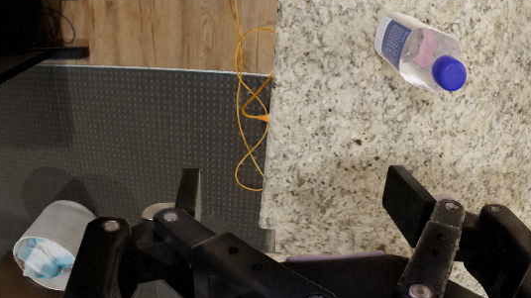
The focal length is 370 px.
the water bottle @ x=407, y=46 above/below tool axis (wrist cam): 4.7 centimetres up.
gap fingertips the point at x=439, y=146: 43.7 centimetres.
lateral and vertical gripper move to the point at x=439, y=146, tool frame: 29.7 centimetres right and 11.1 centimetres down.
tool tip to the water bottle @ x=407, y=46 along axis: 17.6 centimetres.
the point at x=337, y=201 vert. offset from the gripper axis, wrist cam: 21.6 centimetres down.
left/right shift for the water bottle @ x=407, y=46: 14.9 centimetres right.
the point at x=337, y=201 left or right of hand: Right.
